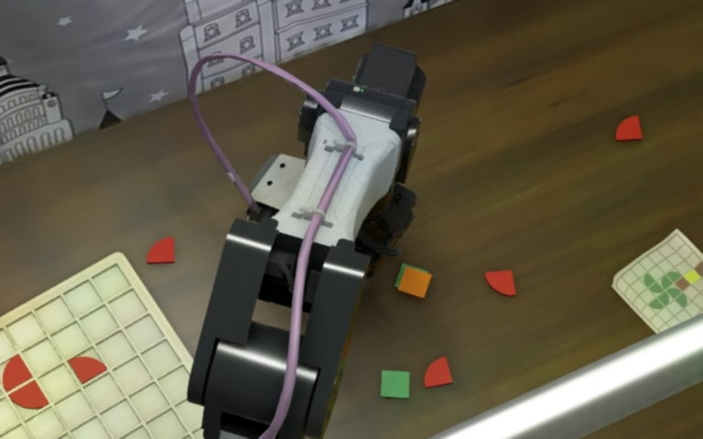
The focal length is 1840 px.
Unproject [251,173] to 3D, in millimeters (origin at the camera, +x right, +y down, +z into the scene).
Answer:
(-93, -43, 1705)

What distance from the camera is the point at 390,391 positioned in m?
1.610

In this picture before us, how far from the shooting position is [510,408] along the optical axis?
50.3 centimetres

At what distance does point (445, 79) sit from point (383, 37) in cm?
7.4

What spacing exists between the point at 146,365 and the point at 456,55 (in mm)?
433

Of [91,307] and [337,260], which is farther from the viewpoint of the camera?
[91,307]

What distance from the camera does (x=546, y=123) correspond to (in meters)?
1.744

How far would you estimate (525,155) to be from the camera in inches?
68.00

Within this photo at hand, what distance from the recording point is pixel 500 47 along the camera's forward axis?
178.0 cm

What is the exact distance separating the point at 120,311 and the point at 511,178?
38.3 centimetres

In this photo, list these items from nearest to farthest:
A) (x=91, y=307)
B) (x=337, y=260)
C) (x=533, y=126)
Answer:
(x=337, y=260) → (x=91, y=307) → (x=533, y=126)

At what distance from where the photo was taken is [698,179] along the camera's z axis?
1.724 meters

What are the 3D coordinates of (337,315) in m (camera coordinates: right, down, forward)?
(-0.009, 0.060, 1.156)

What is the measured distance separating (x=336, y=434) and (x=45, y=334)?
27.2cm

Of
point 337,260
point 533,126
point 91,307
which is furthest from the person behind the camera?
point 533,126

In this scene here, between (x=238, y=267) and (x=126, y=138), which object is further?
(x=126, y=138)

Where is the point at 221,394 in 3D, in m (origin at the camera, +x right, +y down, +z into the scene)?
(-0.083, 0.112, 1.174)

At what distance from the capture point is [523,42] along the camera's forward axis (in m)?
1.783

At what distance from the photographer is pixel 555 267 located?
1676 millimetres

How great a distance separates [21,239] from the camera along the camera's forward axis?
1.663m

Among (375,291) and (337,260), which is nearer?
(337,260)

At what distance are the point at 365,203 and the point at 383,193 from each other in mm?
67

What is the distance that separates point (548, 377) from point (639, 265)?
14.1cm
